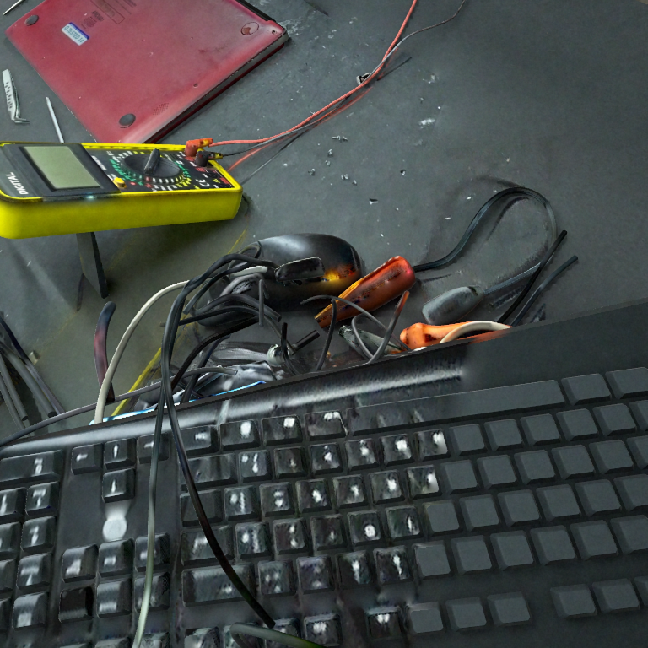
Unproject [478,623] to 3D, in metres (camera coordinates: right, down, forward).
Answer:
(0.070, 0.136, 0.253)

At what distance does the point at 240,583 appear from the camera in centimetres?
25.1

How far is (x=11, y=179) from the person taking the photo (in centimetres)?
38.0

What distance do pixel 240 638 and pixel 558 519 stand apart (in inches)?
6.33

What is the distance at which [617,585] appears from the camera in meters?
0.254

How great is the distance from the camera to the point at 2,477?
316mm

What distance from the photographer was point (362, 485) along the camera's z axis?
29.1 cm

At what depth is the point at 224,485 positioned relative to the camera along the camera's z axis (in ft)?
0.997

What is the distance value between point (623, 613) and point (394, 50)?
48.2cm

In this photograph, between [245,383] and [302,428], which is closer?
[302,428]

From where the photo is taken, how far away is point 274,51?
1.914 ft

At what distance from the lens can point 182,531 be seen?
11.51 inches

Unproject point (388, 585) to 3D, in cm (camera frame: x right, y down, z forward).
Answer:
(3.1, 12.7, 27.0)

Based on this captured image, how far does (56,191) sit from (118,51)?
0.331 m

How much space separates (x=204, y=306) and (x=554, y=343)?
0.251 meters

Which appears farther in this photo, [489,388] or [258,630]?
[489,388]

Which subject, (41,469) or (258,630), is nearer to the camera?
(258,630)
